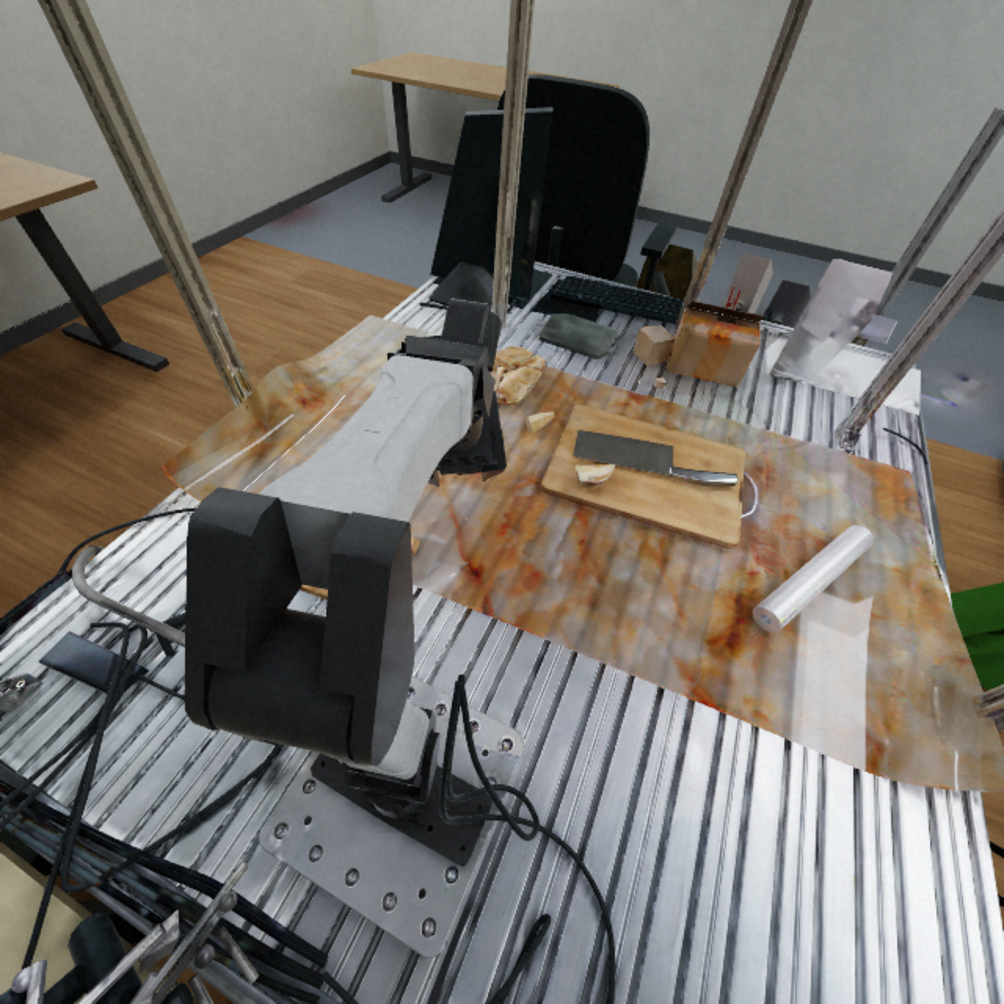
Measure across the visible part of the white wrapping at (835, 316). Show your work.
Physical size ≈ 26.1 cm
Edges: (818, 387), (849, 262)
Size in the image = √((849 − 818)² + (387 − 262)²) = 129 px
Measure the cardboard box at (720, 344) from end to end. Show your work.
Physical size ≈ 16.3 cm
Edges: (676, 334), (756, 353)
Size in the image = √((756 − 676)² + (353 − 334)²) = 82 px
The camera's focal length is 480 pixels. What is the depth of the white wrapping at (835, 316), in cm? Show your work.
Distance from the camera = focal length × physical size ÷ size in the image = 480 × 26.1 ÷ 129 = 97.1 cm
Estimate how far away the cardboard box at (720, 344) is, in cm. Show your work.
Distance from the camera = focal length × physical size ÷ size in the image = 480 × 16.3 ÷ 82 = 95.4 cm
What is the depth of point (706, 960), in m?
0.474
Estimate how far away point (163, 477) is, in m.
1.786
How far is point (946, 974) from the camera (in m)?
0.482
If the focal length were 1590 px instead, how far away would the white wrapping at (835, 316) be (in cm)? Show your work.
Distance from the camera = focal length × physical size ÷ size in the image = 1590 × 26.1 ÷ 129 = 321.7 cm
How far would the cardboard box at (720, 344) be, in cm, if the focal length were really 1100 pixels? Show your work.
Distance from the camera = focal length × physical size ÷ size in the image = 1100 × 16.3 ÷ 82 = 218.7 cm
